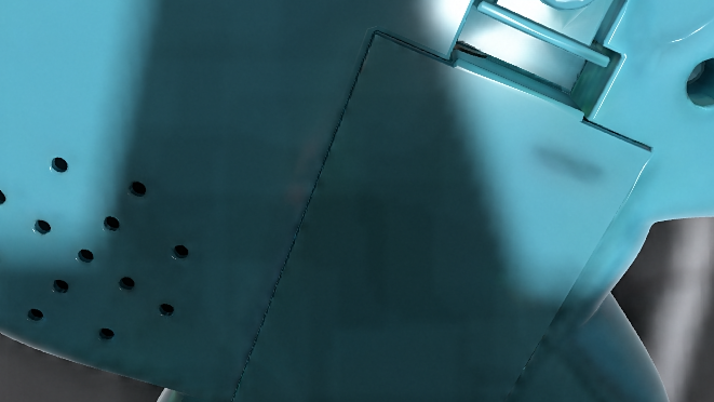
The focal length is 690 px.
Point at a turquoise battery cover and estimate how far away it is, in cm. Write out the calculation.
Pixel: (344, 361)
Edges: (324, 164), (585, 264)
Span in pixels = √((585 - 324)² + (264 - 164)²) = 280 px
True span ≈ 3.0 cm
Distance = focal length · true span / span in pixels = 690 · 3.0 / 280 = 7.4 cm
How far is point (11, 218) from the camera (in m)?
0.072
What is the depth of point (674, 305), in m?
0.109
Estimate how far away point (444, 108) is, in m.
0.068
